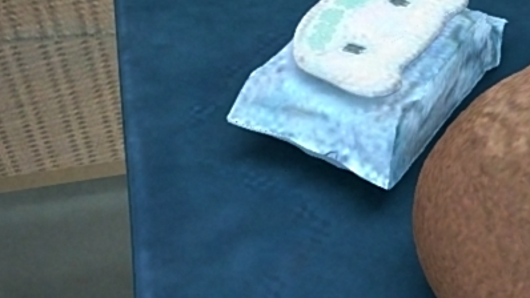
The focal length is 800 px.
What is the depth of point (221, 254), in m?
0.421
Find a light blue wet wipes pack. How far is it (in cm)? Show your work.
Pixel: (364, 44)
Opposite edges: (303, 16), (437, 130)
Size in pixels = sqrt((437 - 303)**2 + (130 - 16)**2) = 176 px
Real size ~ 10.4 cm
Distance = focal length * real size / size in pixels = 800 * 10.4 / 176 = 47.3 cm
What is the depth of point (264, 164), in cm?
46.9
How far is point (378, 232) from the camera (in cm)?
43.3
